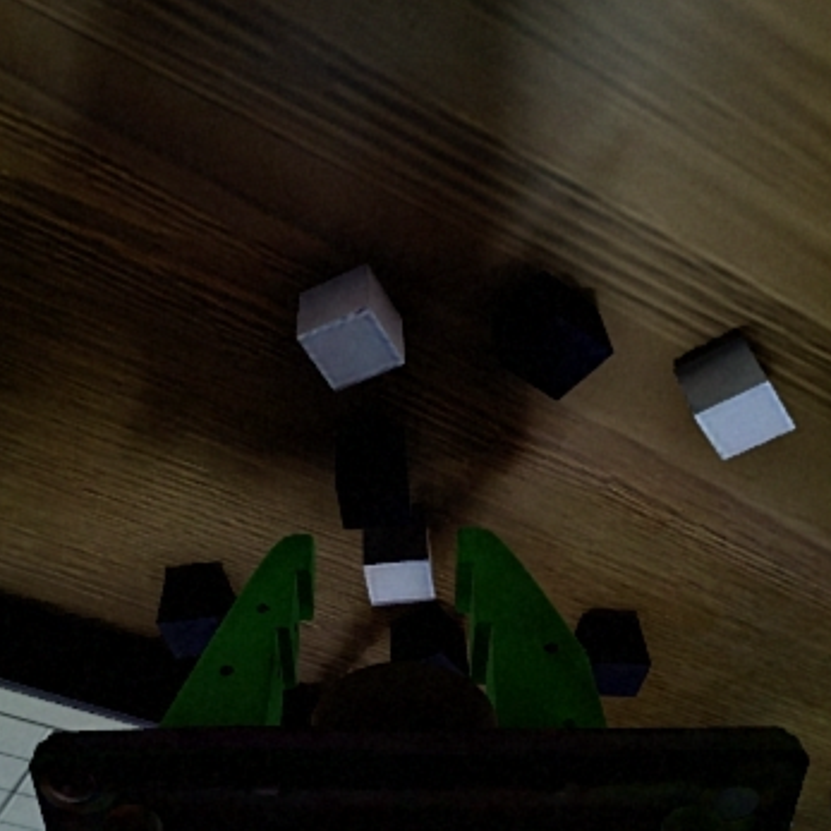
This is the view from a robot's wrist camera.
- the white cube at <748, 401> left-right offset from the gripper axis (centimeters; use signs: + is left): -5
